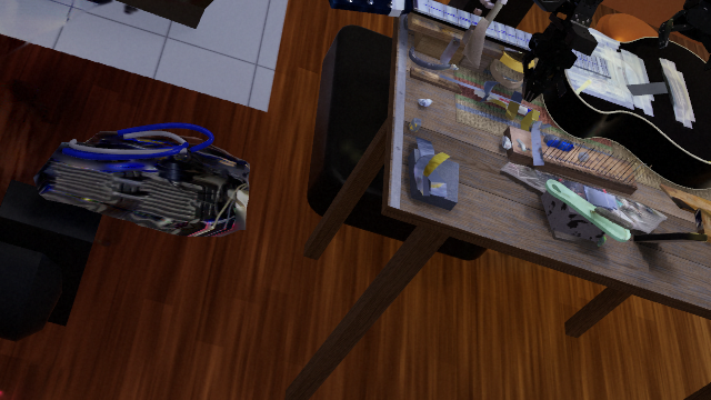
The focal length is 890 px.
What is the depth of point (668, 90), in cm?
198.2
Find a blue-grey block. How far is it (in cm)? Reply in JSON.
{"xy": [451, 168], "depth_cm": 165.7}
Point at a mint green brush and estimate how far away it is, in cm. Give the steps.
Location: (621, 235)
Edge pixels: (545, 187), (629, 234)
Apparent size = √((629 − 545)² + (234 − 187)²) = 96 px
Physical size ≈ 18.2 cm
Distance from the camera = focal length × physical size / apparent size = 890 × 18.2 / 96 = 168.7 cm
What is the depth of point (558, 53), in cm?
169.7
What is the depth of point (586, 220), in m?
1.672
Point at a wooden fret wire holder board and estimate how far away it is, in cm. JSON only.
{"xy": [598, 169], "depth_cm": 182.2}
